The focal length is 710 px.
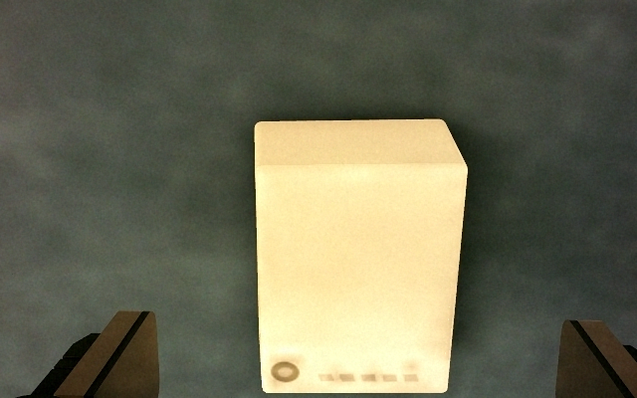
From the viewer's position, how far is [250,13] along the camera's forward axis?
0.576ft

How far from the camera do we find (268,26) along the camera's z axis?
6.97 inches

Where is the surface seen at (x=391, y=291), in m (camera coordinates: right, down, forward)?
(0.019, 0.024, 0.183)

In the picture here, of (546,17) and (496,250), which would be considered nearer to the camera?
(546,17)

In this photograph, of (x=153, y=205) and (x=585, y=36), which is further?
(x=153, y=205)

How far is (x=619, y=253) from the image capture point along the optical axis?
0.673 feet

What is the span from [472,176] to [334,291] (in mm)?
50

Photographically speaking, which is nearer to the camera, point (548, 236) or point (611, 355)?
point (611, 355)

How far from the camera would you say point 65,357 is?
0.135 m

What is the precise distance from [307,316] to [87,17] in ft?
0.312

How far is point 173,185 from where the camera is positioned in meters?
0.199

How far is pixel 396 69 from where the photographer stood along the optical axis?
0.181 metres

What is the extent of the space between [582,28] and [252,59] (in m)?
0.083

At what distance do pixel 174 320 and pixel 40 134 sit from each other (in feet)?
0.229

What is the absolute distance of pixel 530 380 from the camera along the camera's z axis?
0.229m

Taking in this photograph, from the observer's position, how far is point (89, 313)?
0.726ft

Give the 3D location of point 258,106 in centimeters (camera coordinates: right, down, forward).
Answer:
(-1.6, -2.4, 18.7)
